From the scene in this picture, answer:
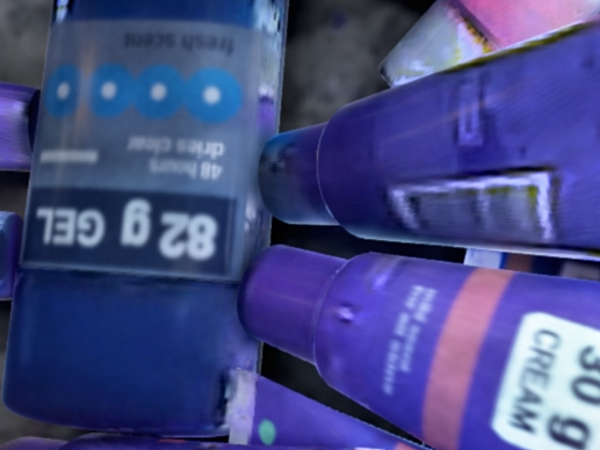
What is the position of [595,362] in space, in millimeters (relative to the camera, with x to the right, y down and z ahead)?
(50, 23, 92)

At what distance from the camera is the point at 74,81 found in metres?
0.148

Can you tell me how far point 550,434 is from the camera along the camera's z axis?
9.1cm

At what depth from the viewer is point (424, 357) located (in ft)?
0.332

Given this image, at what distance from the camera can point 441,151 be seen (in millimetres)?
103

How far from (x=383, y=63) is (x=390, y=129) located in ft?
0.122

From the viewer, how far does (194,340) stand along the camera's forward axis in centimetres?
13.1

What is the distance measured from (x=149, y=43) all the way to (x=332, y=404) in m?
0.097

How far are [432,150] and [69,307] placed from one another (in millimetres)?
88

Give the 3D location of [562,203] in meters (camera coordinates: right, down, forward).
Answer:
(0.044, -0.004, 0.094)

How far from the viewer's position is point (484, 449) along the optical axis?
0.096 m

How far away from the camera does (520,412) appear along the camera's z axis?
94 mm

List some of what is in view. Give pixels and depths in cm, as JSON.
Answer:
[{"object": "dark blue gel stick", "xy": [118, 198], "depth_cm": 14.0}]

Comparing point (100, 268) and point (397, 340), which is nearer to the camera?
point (397, 340)

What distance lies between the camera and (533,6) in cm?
11.9

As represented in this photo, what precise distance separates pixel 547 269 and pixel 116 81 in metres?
0.105
